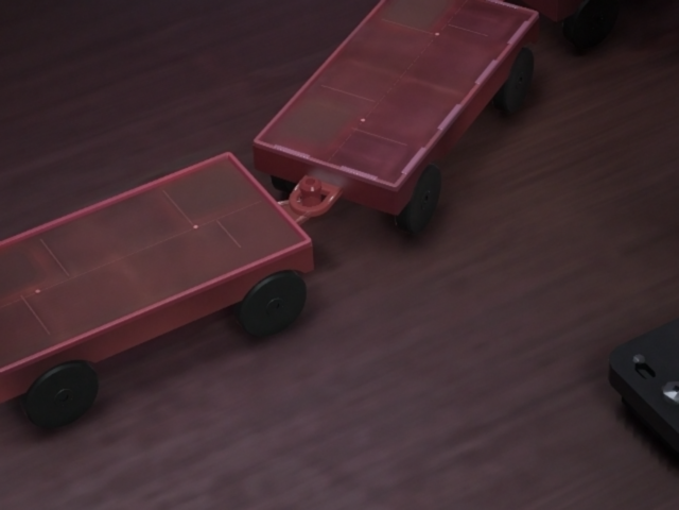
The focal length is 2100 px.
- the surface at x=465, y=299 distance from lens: 92.5 cm
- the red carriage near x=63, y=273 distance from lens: 88.1 cm
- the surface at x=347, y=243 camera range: 95.5 cm
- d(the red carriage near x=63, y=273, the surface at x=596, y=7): 32.2 cm
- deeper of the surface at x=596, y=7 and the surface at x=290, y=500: the surface at x=596, y=7
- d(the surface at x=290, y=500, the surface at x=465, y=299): 13.8 cm
